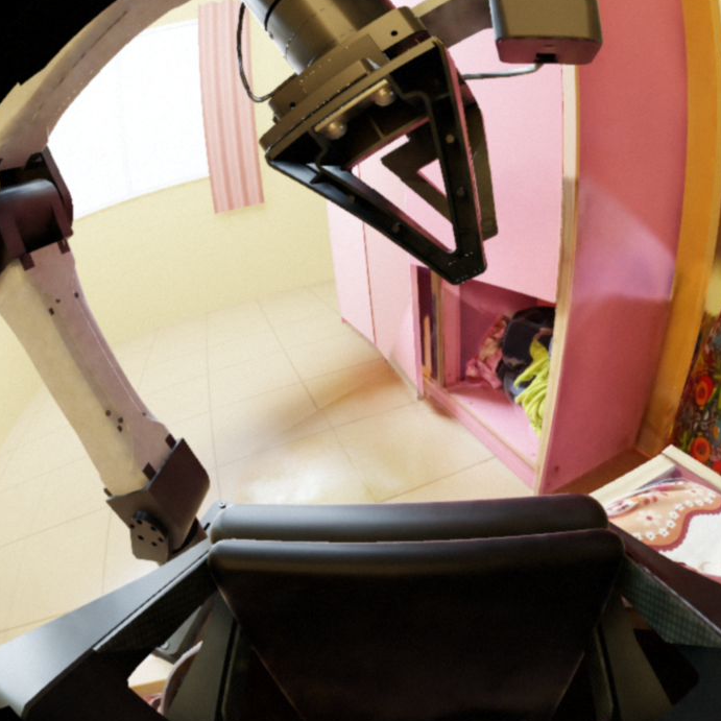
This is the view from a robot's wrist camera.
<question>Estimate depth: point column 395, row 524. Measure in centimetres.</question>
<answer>7.8 cm</answer>
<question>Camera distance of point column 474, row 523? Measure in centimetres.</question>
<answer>7.5 cm</answer>
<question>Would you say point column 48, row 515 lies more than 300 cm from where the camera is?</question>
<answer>No</answer>
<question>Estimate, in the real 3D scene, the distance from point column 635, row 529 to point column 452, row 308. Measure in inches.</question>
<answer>36.8 in</answer>
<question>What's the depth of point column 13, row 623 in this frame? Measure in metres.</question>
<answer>0.656 m</answer>
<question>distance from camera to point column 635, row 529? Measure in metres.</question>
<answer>0.304 m</answer>
